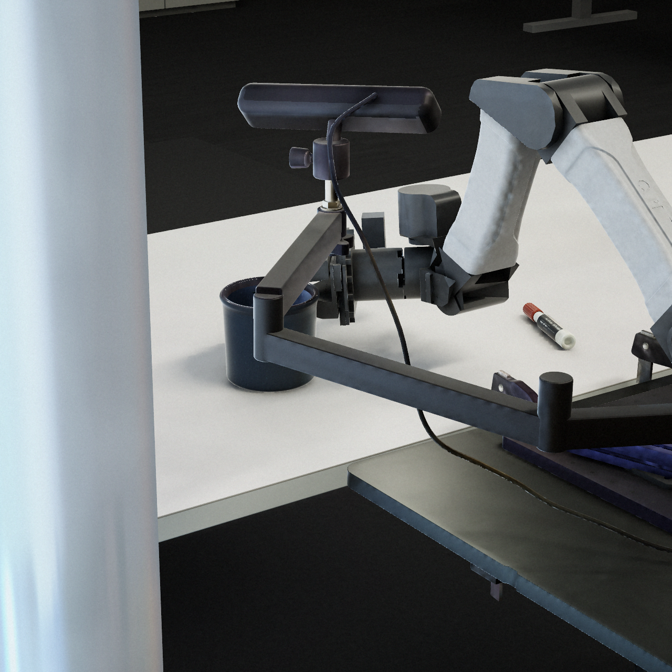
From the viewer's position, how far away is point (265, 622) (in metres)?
3.129

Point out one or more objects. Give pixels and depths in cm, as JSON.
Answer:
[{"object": "marker", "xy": [553, 326], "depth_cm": 201.4}]

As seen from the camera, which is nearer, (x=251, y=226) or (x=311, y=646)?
(x=251, y=226)

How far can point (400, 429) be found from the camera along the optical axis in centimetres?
178.5

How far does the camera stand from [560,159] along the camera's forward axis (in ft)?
5.613

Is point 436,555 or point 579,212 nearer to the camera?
point 579,212

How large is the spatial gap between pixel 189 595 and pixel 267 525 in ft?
1.017

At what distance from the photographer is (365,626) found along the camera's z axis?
311.6cm

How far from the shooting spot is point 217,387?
189.1 centimetres

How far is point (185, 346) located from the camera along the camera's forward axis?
6.582ft

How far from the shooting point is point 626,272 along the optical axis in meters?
2.251

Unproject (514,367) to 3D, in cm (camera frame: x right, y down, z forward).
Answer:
(19.2, 3.4, 194.4)

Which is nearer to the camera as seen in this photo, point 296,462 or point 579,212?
point 296,462

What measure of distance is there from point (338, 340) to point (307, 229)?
56.6cm

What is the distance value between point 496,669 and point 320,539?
0.560 meters

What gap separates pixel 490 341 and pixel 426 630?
1.191 meters

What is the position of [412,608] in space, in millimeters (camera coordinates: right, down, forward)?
(134, 478, 3176)

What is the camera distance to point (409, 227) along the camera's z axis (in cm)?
193.7
